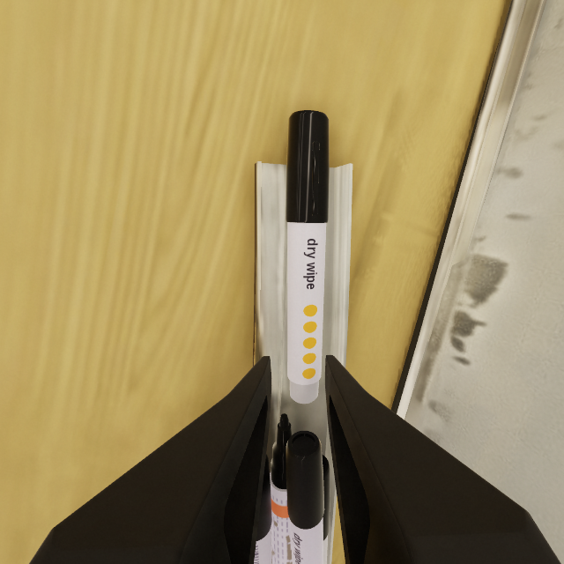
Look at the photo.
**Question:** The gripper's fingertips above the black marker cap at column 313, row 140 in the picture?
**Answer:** Nope.

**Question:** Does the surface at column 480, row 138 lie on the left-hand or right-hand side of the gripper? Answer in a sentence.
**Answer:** Relative to the end effector, the surface at column 480, row 138 falls on the right.

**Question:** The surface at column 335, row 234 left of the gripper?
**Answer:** Nope.

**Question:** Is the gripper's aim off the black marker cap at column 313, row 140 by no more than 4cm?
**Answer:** Nope.

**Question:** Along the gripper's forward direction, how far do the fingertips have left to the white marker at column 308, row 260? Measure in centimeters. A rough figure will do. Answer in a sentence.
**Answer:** In the gripper's forward direction, the gap from the tips to the white marker at column 308, row 260 measures 2cm.

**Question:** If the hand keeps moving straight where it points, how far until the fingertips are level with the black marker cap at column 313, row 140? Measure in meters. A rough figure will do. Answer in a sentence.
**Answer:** The approach-axis offset between the TCP and the black marker cap at column 313, row 140 is 0.03m.

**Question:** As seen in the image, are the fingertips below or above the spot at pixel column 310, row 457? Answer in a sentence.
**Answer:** The fingertips appear above the spot at pixel column 310, row 457 in the image.

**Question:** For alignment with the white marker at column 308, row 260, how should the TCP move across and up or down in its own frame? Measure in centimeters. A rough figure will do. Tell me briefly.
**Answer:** The gripper should go 1cm to the right and 4cm up.

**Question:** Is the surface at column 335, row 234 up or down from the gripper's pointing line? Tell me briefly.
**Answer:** You'd move up.

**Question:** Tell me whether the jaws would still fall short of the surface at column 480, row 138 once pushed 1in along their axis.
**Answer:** Yep.

